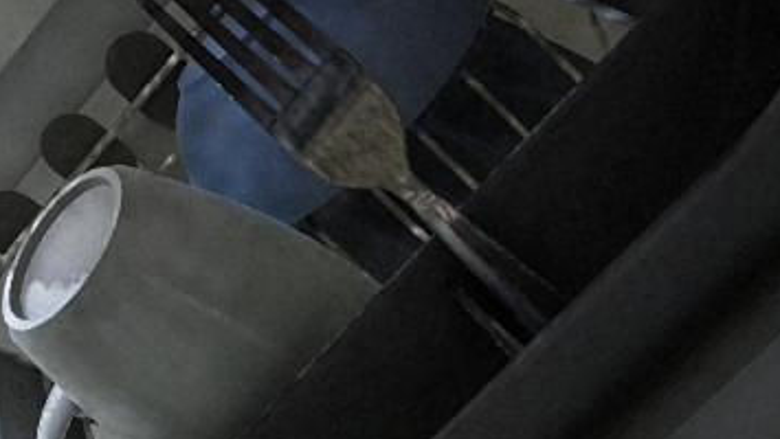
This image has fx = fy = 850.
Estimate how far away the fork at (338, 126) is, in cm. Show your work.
Actual size ≈ 2.6 cm
Edge pixels: (302, 164), (380, 83)
Size in the image = √((380 − 302)² + (164 − 83)²) = 112 px
Depth = focal length × actual size ÷ size in the image = 850 × 2.6 ÷ 112 = 19.7 cm
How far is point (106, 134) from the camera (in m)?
0.463
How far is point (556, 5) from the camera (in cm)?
46.1
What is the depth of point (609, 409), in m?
0.192
